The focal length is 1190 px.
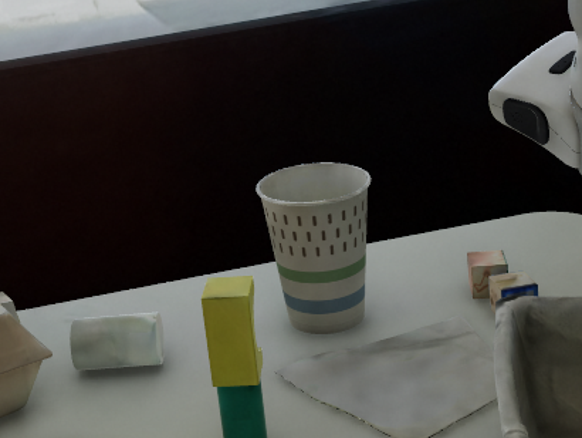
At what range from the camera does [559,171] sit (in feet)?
5.48

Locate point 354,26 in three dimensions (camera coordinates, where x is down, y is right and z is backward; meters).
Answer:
(-0.254, 0.084, -1.572)

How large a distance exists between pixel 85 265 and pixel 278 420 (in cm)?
78.6

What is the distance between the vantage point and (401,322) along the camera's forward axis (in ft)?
3.10

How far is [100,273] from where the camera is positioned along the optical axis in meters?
1.57

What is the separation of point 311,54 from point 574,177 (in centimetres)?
40.9

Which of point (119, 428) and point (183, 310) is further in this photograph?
point (183, 310)

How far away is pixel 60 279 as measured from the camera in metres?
1.56

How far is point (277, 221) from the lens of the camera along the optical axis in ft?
2.97

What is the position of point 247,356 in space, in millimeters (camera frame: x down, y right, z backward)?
(84, -27, -743)

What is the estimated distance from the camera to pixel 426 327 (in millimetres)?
929

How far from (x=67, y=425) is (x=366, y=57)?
85.7 cm

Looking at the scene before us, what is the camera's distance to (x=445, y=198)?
1643mm

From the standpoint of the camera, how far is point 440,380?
2.800ft

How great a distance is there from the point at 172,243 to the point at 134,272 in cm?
6.3

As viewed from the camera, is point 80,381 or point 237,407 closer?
point 237,407

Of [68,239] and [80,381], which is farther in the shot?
[68,239]
